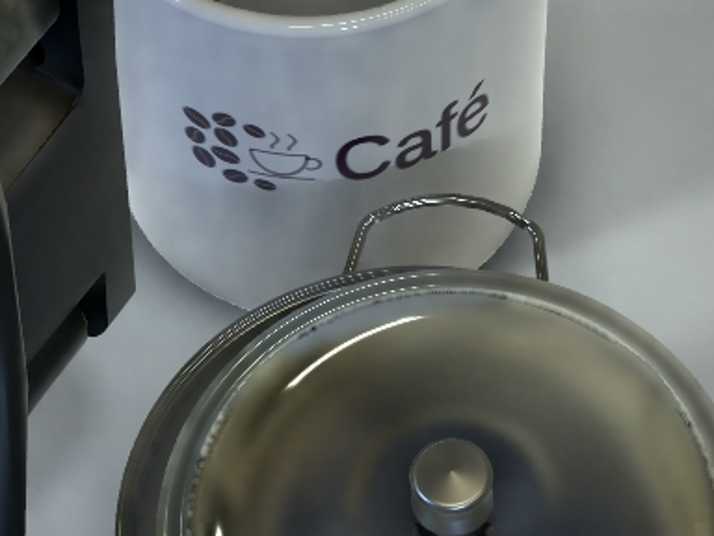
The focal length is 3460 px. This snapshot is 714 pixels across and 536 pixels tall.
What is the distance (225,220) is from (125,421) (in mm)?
45

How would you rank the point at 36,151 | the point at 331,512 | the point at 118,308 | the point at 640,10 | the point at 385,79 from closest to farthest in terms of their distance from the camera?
1. the point at 36,151
2. the point at 118,308
3. the point at 331,512
4. the point at 385,79
5. the point at 640,10

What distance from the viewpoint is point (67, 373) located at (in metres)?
0.642

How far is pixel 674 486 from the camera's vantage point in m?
0.539

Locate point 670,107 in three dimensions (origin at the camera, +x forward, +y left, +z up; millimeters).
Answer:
(669, -61, 31)

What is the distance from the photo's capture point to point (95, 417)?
2.089ft

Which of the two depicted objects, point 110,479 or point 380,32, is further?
point 110,479

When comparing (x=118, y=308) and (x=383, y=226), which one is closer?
(x=118, y=308)

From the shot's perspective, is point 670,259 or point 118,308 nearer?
point 118,308

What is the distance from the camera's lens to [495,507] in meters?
0.536

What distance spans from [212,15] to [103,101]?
0.286m

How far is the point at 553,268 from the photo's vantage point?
0.650 m

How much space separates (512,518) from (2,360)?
0.315 m

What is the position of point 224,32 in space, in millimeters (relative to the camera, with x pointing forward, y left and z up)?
(565, 22, 38)

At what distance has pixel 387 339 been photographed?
55.4 cm

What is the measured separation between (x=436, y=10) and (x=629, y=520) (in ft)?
0.300

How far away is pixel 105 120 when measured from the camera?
282mm

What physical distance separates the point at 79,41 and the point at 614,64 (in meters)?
0.412

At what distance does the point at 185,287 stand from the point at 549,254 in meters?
0.069

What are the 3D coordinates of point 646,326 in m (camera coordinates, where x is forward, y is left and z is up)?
(0.644, -0.054, -0.011)

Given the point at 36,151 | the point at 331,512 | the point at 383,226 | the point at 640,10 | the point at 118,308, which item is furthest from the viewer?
the point at 640,10

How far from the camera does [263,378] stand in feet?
1.816

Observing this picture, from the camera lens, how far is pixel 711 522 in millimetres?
539
